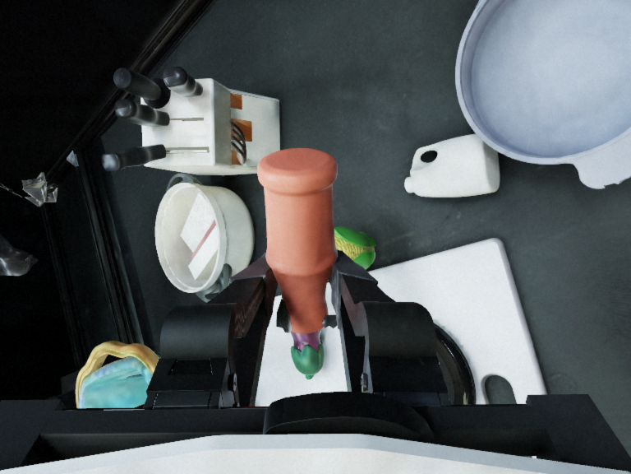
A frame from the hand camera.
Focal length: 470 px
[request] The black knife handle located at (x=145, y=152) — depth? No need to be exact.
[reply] Somewhere near 36 centimetres.
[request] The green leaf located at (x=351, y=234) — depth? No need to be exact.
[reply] Somewhere near 38 centimetres.
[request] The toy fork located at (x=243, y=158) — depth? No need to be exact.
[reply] Somewhere near 40 centimetres.
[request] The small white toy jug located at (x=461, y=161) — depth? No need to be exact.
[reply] Somewhere near 33 centimetres.
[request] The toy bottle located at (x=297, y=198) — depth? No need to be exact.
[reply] Somewhere near 16 centimetres.
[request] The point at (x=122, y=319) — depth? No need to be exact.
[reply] Somewhere near 69 centimetres.
